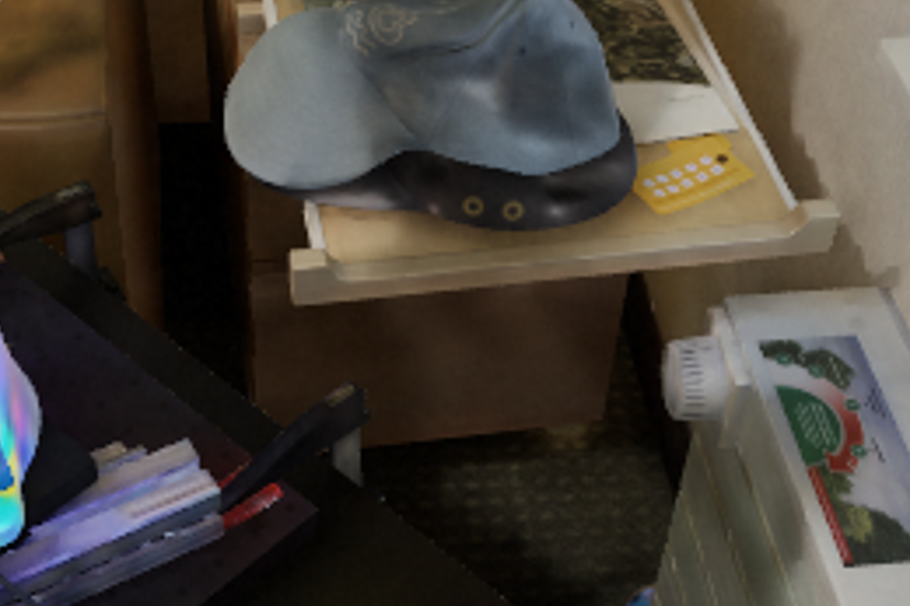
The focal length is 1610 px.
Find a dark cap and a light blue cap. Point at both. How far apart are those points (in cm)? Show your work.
Dark cap: pixel (551, 194), depth ≈ 111.9 cm
Light blue cap: pixel (330, 85), depth ≈ 113.2 cm
Gap in the image plane ≈ 17.2 cm
Depth gap = 113.2 - 111.9 = 1.3 cm
Total distance = sqrt(gap in the image plane^2 + depth gap^2) = sqrt(17.2^2 + 1.3^2) = 17.2 cm
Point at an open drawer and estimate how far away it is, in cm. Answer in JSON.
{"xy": [365, 239], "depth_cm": 111.4}
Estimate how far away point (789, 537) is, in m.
1.108
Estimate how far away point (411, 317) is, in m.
1.640
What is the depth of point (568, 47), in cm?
112.2
